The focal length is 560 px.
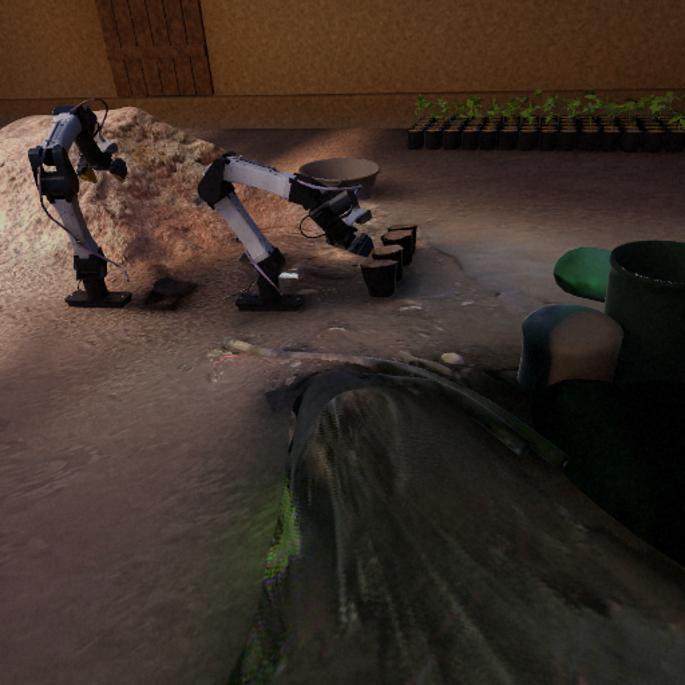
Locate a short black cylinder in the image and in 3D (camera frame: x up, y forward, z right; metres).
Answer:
(375, 270), at (0.208, 1.640, 0.095)

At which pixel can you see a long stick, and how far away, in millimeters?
(539, 443), 960 millimeters

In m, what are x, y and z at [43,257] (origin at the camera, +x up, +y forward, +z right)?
(0.287, 1.905, -1.011)

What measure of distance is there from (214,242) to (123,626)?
1515mm

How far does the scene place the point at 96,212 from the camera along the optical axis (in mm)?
1986

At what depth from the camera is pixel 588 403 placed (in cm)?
95.2

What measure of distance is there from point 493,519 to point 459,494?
0.220ft

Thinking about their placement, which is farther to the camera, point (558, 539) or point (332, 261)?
point (332, 261)

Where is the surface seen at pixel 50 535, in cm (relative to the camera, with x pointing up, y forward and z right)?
(-33.3, 97.1, -50.4)

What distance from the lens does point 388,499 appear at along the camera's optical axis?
944 millimetres

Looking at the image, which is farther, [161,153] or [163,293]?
[161,153]

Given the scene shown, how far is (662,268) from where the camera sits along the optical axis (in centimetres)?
114.2

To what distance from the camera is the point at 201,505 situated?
1009 millimetres

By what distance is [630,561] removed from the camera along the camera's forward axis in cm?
84.2

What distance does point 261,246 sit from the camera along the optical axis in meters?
1.556

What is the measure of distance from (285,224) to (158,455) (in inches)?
54.76

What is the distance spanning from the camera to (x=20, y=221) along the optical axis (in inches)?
77.14

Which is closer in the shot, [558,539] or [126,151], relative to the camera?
[558,539]

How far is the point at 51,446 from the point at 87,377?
25.7 cm
